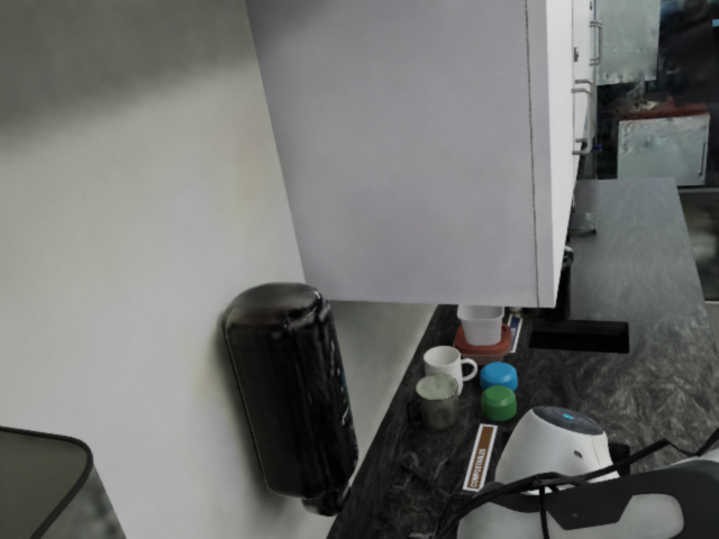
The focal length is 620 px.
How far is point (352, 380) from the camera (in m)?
1.026
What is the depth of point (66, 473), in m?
0.254
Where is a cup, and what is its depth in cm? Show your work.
Pixel: (430, 387)
Edges: (433, 374), (433, 427)
Apparent size = 427 − 374 = 53 px
Physical size ≈ 11.1 cm
Depth = focal length × physical size / apparent size = 620 × 11.1 / 53 = 129.8 cm
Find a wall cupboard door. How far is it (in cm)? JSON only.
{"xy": [552, 219], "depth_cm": 70.4}
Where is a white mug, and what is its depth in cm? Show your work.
Pixel: (444, 363)
Edges: (424, 352), (470, 379)
Apparent size = √((470 − 424)² + (379 − 352)²) = 53 px
Physical size ≈ 11.3 cm
Depth = focal length × physical size / apparent size = 620 × 11.3 / 53 = 132.2 cm
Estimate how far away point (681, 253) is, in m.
1.796
